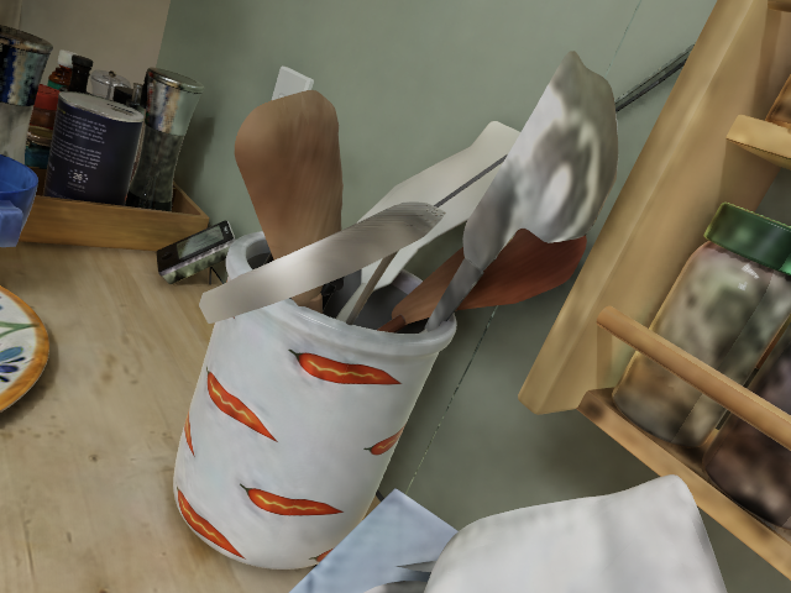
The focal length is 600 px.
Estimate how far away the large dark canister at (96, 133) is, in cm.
70.9
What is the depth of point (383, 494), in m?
0.472
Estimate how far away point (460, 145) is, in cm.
43.5
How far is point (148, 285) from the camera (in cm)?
64.4
